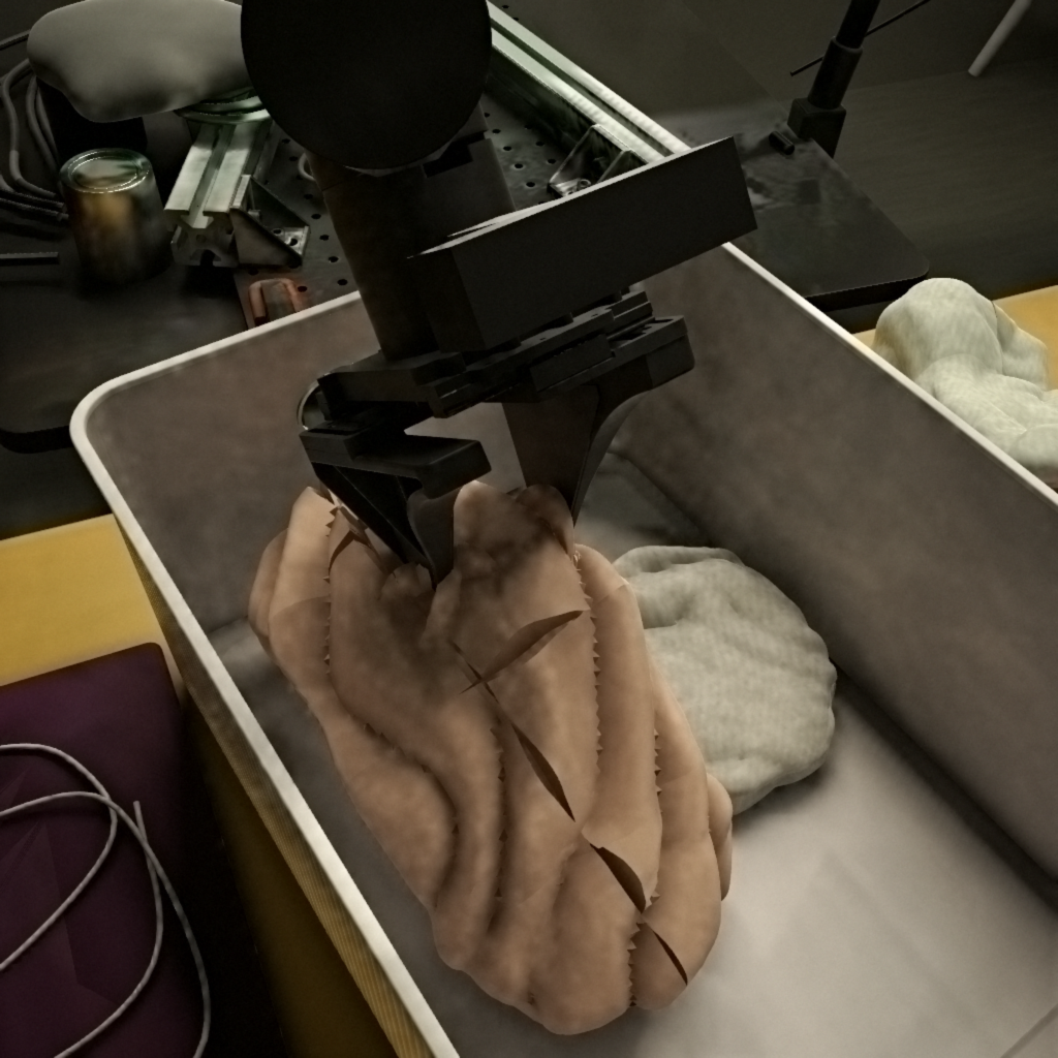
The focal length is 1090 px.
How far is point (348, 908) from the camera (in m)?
0.29
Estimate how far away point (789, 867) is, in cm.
46.5
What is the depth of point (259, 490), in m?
0.49
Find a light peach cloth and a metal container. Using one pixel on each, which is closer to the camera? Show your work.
Light peach cloth: at (495, 742), depth ≈ 38.6 cm
Metal container: at (130, 211), depth ≈ 65.7 cm
Depths: 38.6 < 65.7
Answer: light peach cloth
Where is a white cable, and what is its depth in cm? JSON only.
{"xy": [111, 805], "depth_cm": 45.3}
